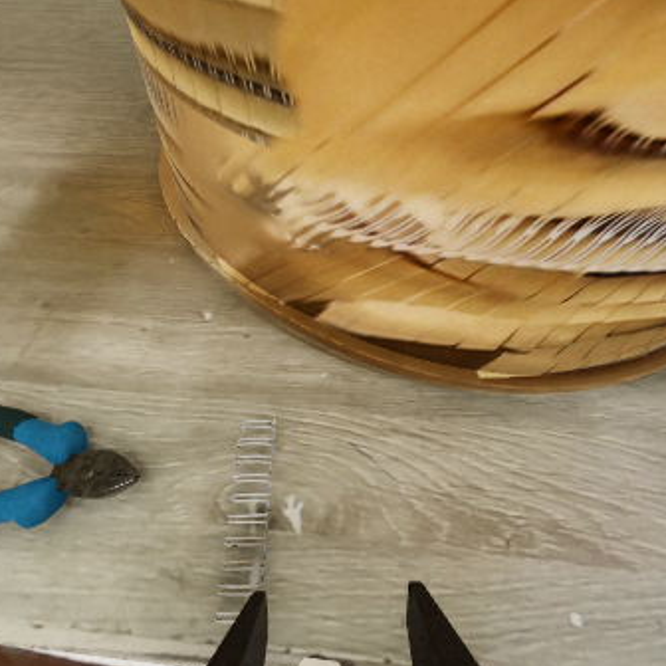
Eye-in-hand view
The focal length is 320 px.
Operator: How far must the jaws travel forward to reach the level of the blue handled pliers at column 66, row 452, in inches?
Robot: 2.7 inches.
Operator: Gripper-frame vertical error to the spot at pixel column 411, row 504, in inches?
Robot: Down: 1.1 inches.
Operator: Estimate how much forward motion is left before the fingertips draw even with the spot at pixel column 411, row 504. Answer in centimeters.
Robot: 6.5 centimeters.
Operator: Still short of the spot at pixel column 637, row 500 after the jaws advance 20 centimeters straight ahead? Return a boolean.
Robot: False
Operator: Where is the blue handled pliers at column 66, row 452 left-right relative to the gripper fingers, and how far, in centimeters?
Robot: Left: 12.6 centimeters.
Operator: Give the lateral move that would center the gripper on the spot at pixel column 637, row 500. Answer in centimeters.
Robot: Right: 14.5 centimeters.
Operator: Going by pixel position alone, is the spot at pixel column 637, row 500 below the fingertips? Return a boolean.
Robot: False.
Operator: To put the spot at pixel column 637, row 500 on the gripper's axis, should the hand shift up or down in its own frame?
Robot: Down.
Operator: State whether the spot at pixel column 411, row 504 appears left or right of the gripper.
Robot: Right.
